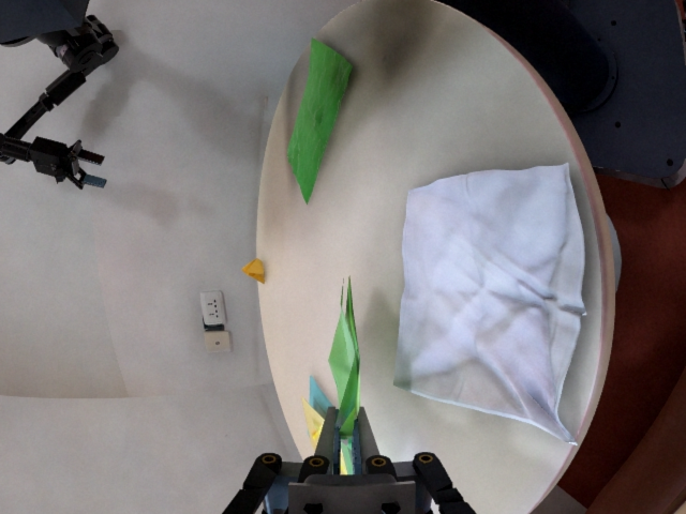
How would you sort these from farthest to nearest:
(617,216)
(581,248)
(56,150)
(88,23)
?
(617,216), (56,150), (88,23), (581,248)

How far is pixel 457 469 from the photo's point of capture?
7.75 inches

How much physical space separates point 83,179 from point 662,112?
3.953 feet

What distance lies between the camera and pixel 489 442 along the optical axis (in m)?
0.173

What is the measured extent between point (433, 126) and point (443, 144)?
18 millimetres

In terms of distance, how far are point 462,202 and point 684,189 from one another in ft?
2.512

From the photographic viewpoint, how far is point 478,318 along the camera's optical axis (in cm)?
18.5

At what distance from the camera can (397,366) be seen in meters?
0.241

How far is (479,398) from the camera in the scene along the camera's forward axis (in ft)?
0.532

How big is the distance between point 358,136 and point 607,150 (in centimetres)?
48.7

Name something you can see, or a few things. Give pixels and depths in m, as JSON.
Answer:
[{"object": "green sheet", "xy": [310, 116], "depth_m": 0.434}, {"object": "white creased sheet", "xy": [476, 256], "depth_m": 0.178}, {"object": "white socket", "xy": [207, 298], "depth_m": 0.959}]

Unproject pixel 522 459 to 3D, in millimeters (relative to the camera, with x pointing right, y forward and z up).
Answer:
(112, 146, -127)

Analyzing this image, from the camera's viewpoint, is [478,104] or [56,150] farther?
[56,150]

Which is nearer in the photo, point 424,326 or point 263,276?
point 424,326

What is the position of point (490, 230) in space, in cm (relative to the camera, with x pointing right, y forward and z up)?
(8.2, 16.2, 1.5)

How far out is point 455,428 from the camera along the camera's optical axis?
20.3 centimetres

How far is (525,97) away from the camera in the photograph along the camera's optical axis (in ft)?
0.467

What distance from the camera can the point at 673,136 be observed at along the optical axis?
0.287 m
